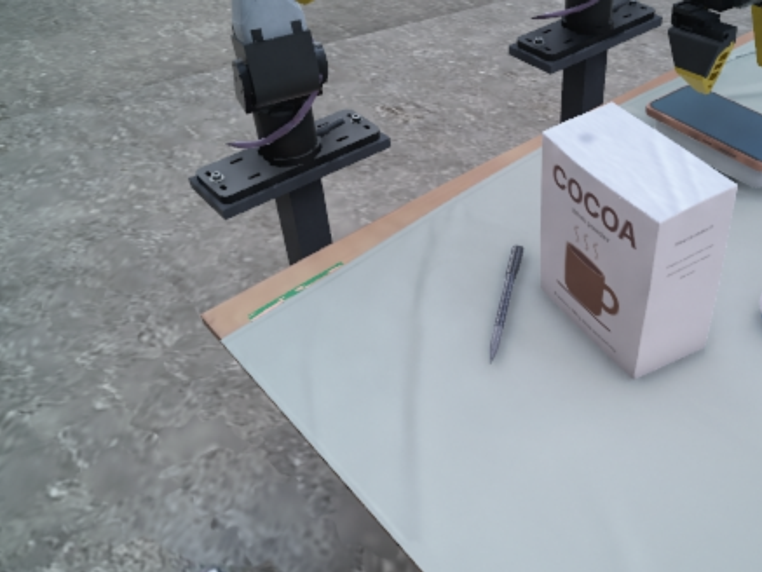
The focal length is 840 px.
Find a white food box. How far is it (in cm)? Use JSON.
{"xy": [600, 269], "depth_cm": 64.5}
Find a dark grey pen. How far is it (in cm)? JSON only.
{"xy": [506, 293], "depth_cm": 74.3}
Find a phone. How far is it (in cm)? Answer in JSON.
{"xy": [726, 121], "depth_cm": 87.9}
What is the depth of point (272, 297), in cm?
77.8
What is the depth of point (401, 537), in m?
0.585
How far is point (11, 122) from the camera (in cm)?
210.5
